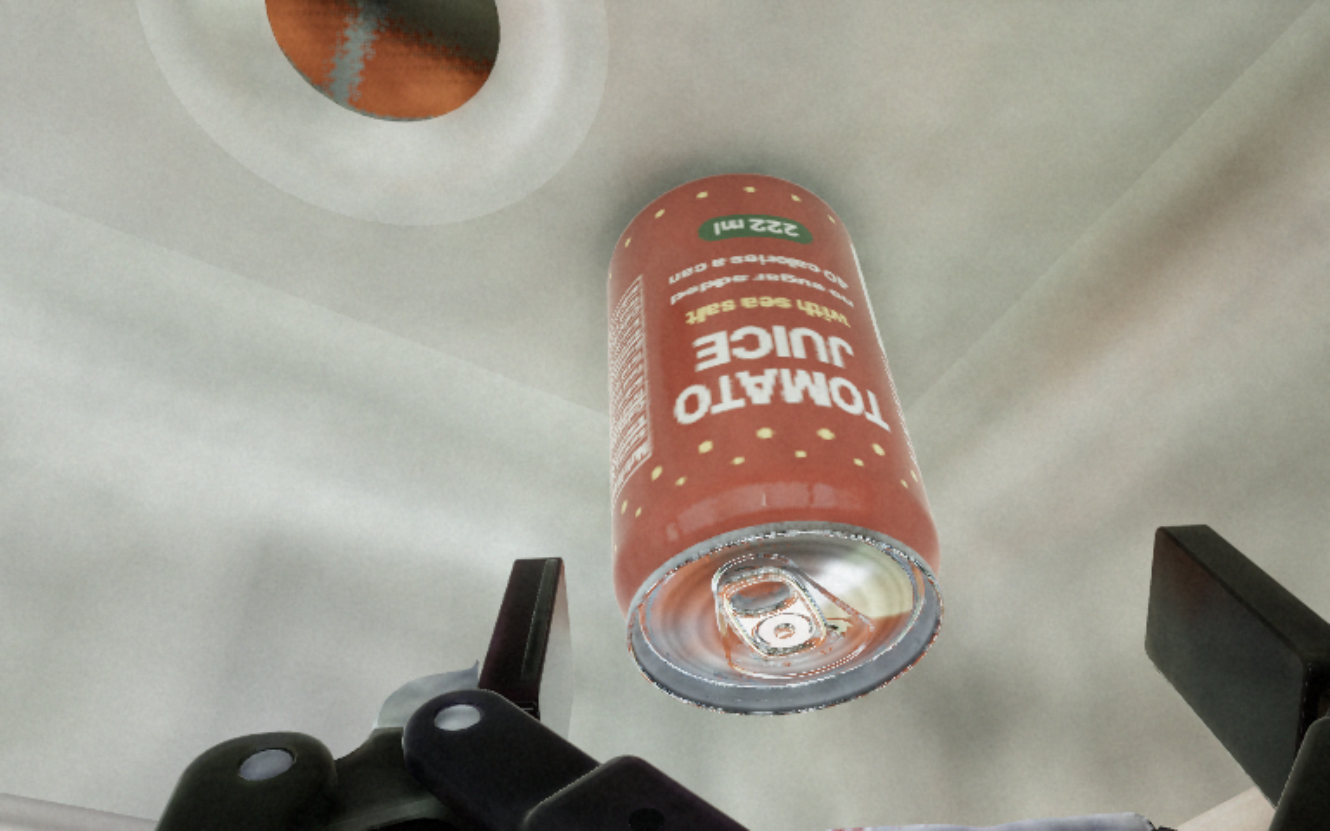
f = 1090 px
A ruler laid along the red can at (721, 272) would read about 10.9 centimetres.
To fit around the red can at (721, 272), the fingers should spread 5.3 centimetres.
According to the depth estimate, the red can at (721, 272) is 20.7 centimetres from the camera.
